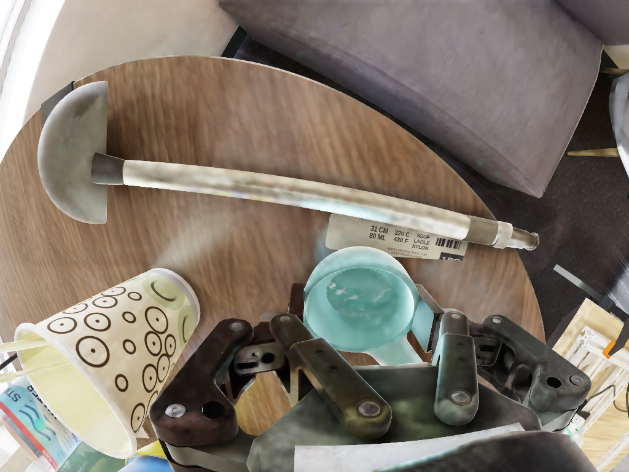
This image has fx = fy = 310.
The depth of the long-handled utensil at 80,169 is 11.9 cm.
Of the spot at 101,166 and the spot at 26,100, the lower depth value goes to the spot at 101,166.
Seen from the camera, the patterned paper cup at 117,393 lies at a depth of 10.3 cm.
The camera sees the spot at 381,403 at a depth of 6.8 cm.
The z-distance from the camera to the spot at 244,287 is 19.9 cm.
When the spot at 354,122 and the spot at 531,266 are compared by camera distance, the farther is the spot at 531,266.
The spot at 152,310 is at a depth of 15.6 cm.
